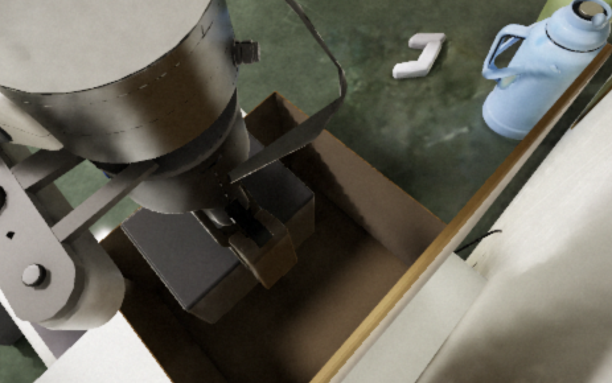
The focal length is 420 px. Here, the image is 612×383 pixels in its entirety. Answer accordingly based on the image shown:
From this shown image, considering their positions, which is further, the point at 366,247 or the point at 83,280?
the point at 366,247

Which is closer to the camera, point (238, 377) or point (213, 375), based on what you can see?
point (213, 375)

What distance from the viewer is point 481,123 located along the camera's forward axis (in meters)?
1.17

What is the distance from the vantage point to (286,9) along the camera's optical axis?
1.39m

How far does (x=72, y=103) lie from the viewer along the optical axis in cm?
12.2

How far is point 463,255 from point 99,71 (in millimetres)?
1038

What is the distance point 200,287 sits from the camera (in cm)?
29.2

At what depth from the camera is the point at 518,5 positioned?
1328 millimetres

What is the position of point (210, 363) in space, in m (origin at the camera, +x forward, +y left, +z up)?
(0.521, 0.117, -0.208)

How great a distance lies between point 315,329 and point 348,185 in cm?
18.7

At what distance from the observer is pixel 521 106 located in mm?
1020

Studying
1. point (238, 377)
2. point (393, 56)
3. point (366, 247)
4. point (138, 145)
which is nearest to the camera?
point (138, 145)

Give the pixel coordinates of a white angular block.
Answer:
(426, 57)

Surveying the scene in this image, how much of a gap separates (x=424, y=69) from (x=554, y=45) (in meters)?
0.39

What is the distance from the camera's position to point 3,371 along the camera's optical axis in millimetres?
998

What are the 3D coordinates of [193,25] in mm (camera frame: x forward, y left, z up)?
(125, 35, 51)

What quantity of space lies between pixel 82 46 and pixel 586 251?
0.32 metres

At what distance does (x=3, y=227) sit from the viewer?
0.16 m
